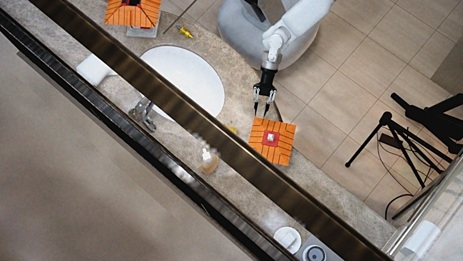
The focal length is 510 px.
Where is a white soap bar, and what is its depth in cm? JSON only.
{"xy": [284, 242], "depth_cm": 202.5}
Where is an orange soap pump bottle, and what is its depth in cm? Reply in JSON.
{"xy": [207, 167], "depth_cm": 208.3}
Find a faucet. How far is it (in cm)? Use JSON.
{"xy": [142, 105], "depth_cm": 215.1}
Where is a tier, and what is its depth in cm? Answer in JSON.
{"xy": [277, 145], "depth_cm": 200.3}
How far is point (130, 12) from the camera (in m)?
2.18
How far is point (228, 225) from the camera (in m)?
2.66
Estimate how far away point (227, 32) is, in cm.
299.9
